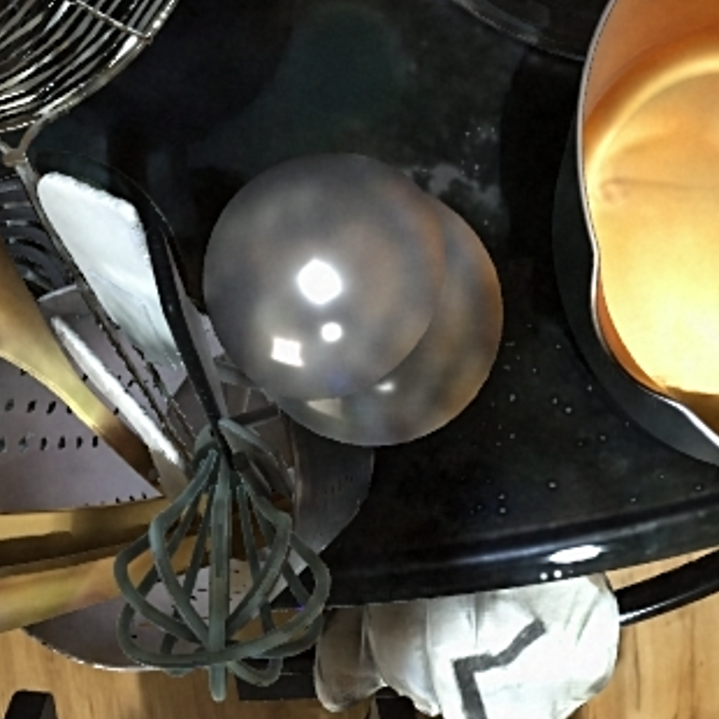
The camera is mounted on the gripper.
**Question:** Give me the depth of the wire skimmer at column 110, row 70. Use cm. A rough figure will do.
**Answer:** 15 centimeters.

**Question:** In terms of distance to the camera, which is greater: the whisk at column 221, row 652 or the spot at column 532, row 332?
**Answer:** The farther one is the spot at column 532, row 332.

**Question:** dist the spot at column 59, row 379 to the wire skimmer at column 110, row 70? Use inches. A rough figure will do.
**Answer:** Looks like 4 inches.

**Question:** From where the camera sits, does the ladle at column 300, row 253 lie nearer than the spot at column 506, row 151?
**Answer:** yes

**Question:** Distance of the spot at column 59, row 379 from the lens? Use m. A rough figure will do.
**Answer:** About 0.22 meters.

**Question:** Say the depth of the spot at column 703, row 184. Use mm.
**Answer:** About 333 millimeters.

